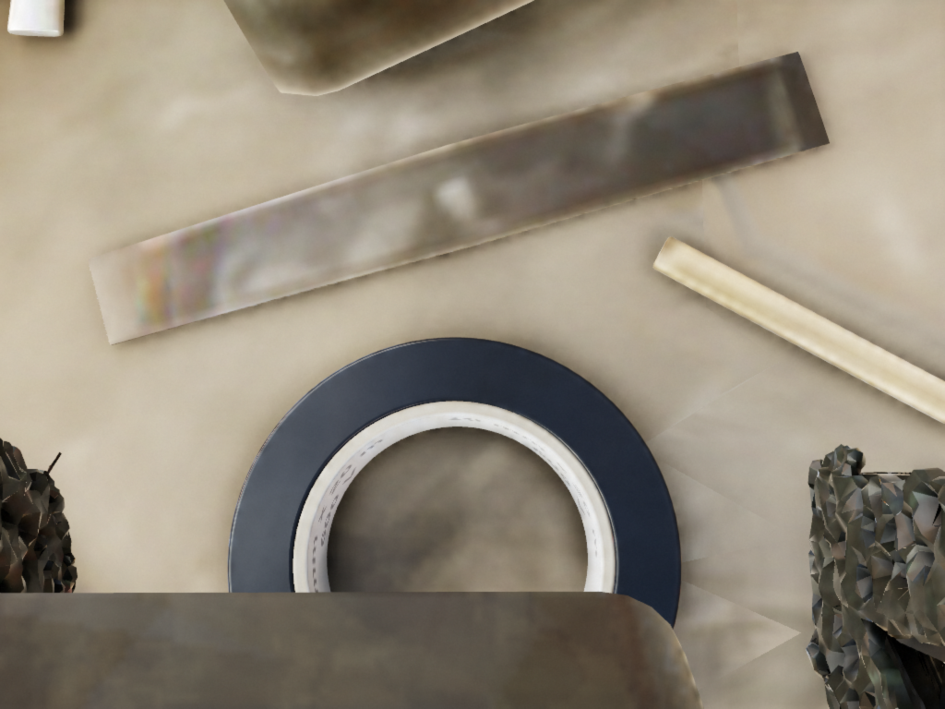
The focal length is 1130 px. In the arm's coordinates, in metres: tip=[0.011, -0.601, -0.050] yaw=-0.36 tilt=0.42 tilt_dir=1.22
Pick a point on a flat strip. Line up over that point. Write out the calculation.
Flat strip: pixel (330, 251)
Where the gripper would land: (446, 529)
Offset right in the image: about -0.016 m
Offset up in the image: about 0.040 m
Image right, in the arm's axes = (cos(yaw), sin(yaw)) = (cos(-0.36), sin(-0.36)) = (0.936, -0.352)
Image up, in the arm's axes = (-sin(yaw), cos(yaw)) = (0.352, 0.936)
Move = offset right * image right + offset up * image up = -0.016 * (0.936, -0.352) + 0.040 * (0.352, 0.936) = (-0.001, 0.043) m
Goal = tip + move = (0.011, -0.601) + (-0.001, 0.043) = (0.010, -0.558) m
Distance to move = sqrt((-0.001)^2 + 0.043^2) = 0.043 m
Lined up already (within 0.02 m)? 0.043 >= 0.02, so no
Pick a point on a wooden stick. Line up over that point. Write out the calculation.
Wooden stick: pixel (728, 281)
Where the gripper would land: (446, 529)
Offset right in the image: about 0.040 m
Offset up in the image: about 0.035 m
Image right, in the arm's axes = (cos(yaw), sin(yaw)) = (cos(-0.36), sin(-0.36)) = (0.936, -0.352)
Image up, in the arm's axes = (-sin(yaw), cos(yaw)) = (0.352, 0.936)
Move = offset right * image right + offset up * image up = 0.040 * (0.936, -0.352) + 0.035 * (0.352, 0.936) = (0.050, 0.019) m
Goal = tip + move = (0.011, -0.601) + (0.050, 0.019) = (0.061, -0.582) m
Distance to move = sqrt(0.050^2 + 0.019^2) = 0.053 m
Lined up already (within 0.02 m)? 0.053 >= 0.02, so no
